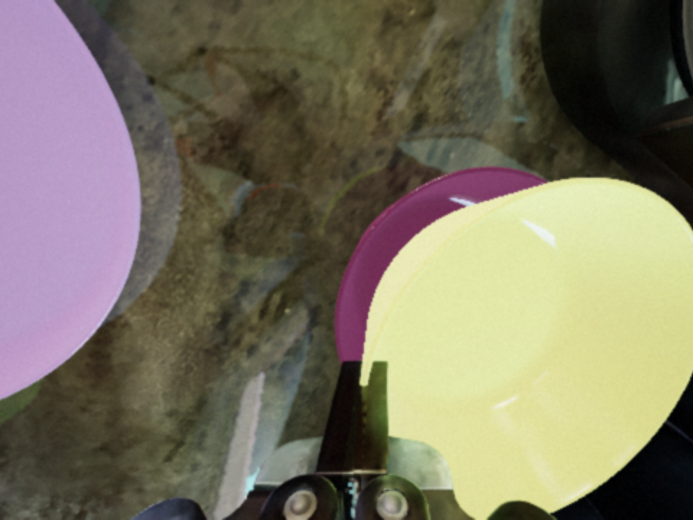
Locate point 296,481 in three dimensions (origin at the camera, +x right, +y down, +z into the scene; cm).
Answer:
(-0.7, 3.7, 5.6)

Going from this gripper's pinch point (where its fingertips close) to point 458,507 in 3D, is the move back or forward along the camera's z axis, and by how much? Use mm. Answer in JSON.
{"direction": "back", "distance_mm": 43}

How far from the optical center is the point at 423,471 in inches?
2.43

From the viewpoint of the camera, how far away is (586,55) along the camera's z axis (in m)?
0.131

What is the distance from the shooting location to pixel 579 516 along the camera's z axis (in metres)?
0.198

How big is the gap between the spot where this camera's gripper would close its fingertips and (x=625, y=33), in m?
0.179

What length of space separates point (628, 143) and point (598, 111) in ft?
0.082

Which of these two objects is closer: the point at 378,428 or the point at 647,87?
the point at 378,428

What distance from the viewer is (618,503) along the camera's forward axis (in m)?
0.164

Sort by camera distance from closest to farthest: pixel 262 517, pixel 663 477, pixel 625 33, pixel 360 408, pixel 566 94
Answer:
pixel 262 517 < pixel 360 408 < pixel 625 33 < pixel 566 94 < pixel 663 477

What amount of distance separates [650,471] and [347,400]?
228 millimetres

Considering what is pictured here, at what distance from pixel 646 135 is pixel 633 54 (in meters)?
0.035

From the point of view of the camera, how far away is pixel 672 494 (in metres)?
0.162

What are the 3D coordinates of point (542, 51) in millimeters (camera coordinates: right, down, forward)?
(97, -102, 149)

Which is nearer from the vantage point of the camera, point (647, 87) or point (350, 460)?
point (350, 460)

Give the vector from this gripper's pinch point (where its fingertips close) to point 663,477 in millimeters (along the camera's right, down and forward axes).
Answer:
(183, 91, 73)

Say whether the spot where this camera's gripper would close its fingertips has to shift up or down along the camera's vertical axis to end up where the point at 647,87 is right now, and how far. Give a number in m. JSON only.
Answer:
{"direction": "up", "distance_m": 0.117}

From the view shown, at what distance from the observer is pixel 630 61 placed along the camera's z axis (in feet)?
0.424

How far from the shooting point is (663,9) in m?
0.124

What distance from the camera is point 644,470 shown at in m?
0.176

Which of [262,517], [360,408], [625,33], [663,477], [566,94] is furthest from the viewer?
[663,477]

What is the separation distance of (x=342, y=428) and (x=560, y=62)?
0.180 meters

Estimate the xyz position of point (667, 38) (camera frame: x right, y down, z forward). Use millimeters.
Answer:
(144, -98, 128)

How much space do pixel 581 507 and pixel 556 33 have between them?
28.5cm

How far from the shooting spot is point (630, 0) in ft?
0.401

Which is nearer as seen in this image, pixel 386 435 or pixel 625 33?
pixel 386 435

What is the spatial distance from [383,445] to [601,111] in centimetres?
17.3
